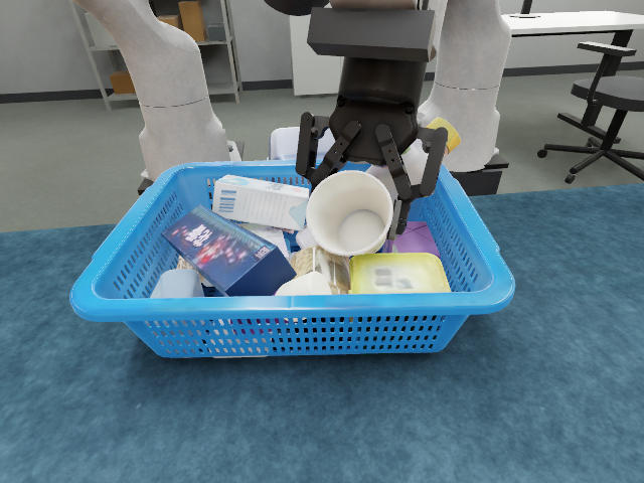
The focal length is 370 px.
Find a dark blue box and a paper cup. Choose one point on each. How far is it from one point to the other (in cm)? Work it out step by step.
Dark blue box: pixel (251, 261), depth ~ 30.2 cm
Paper cup: pixel (360, 217), depth ~ 41.0 cm
Gap across the image ~ 10.8 cm
Depth gap = 41.0 - 30.2 = 10.8 cm
Total distance = sqrt(gap across the image**2 + depth gap**2) = sqrt(10.8**2 + 10.8**2) = 15.3 cm
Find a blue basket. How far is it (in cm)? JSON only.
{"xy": [109, 264], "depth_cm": 32.0}
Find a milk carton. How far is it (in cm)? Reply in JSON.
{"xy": [266, 199], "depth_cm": 42.4}
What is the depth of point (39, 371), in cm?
36.0
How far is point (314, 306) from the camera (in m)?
0.271
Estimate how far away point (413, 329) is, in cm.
33.4
